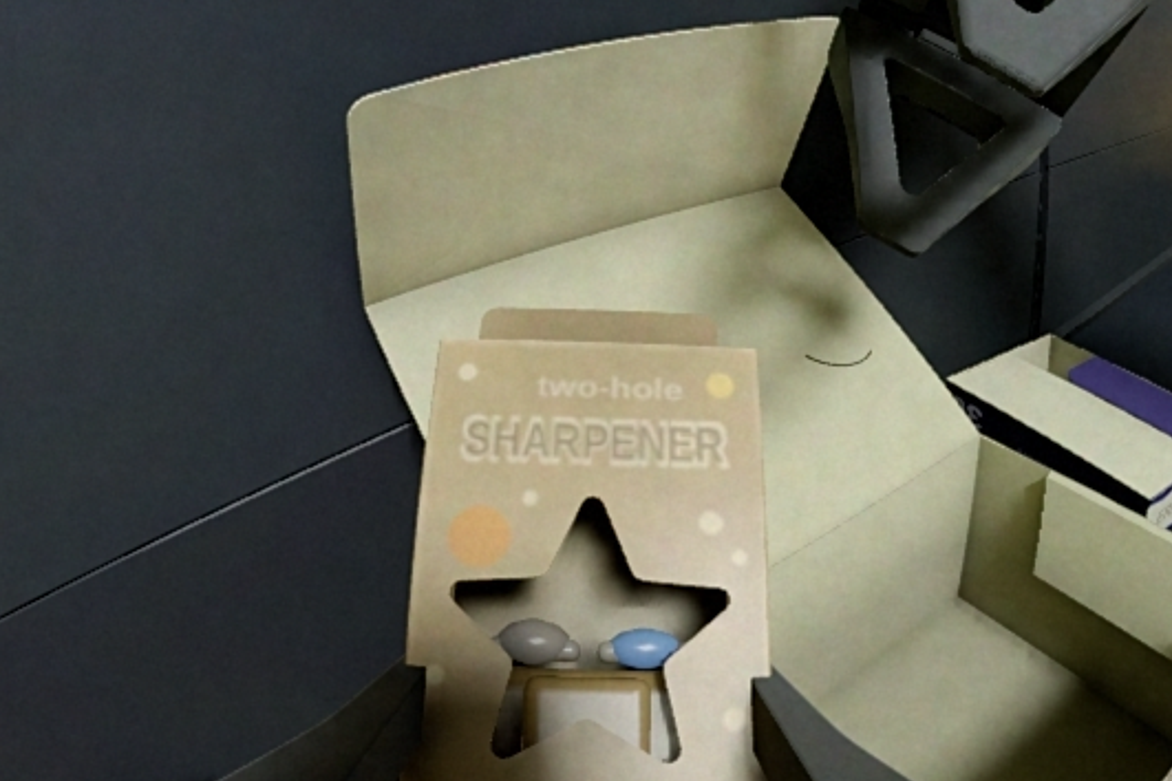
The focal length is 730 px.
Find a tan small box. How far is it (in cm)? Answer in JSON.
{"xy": [555, 643], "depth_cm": 10.1}
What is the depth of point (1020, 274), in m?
0.499
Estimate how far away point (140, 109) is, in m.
0.196
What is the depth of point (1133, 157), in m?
0.554
